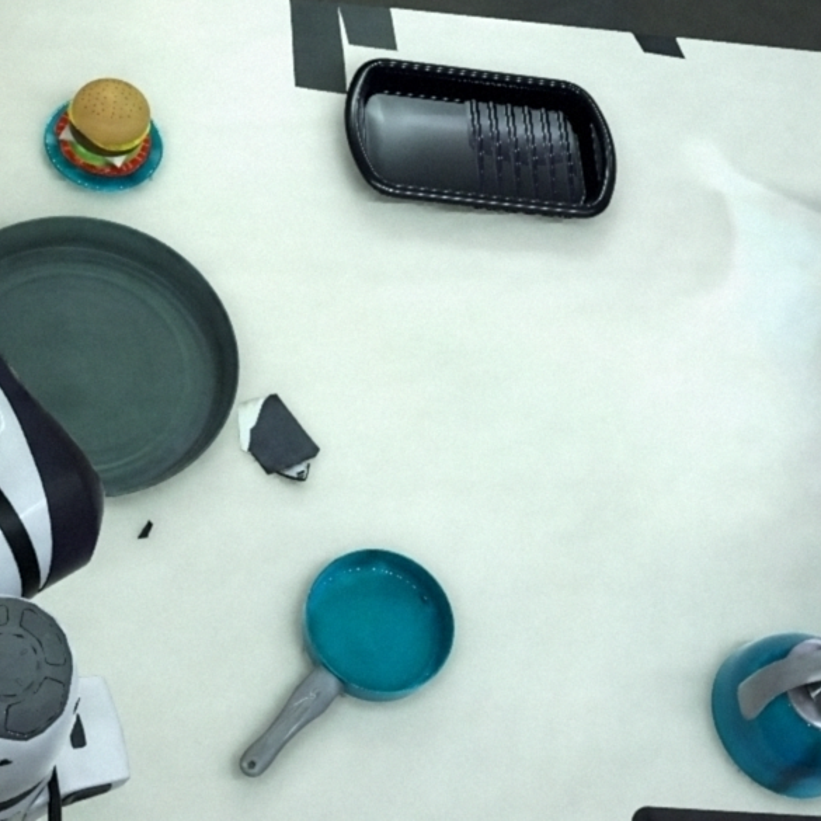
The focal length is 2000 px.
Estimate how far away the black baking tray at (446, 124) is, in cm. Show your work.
Physical size ≈ 25.2 cm
Opposite edges: (343, 122), (615, 156)
Apparent size = sqrt((615 - 343)^2 + (156 - 122)^2) = 274 px
Depth = focal length * physical size / apparent size = 2000 * 25.2 / 274 = 183.9 cm
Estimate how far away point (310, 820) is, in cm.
141.6
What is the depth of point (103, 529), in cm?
150.6
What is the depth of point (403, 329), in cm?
167.8
